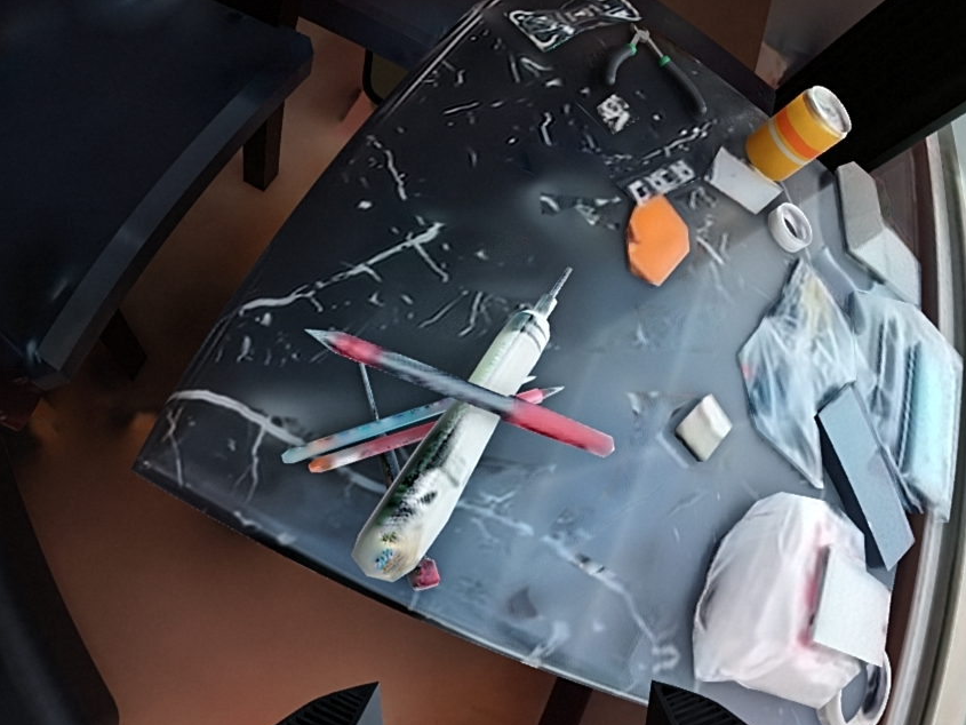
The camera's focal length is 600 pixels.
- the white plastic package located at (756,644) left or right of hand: Right.
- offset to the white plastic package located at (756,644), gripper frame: 142 millimetres right, 77 millimetres down, 164 millimetres forward.
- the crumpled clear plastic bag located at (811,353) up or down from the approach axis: Up.
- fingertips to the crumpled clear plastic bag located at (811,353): 394 millimetres.
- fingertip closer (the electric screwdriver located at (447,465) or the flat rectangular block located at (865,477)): The electric screwdriver.
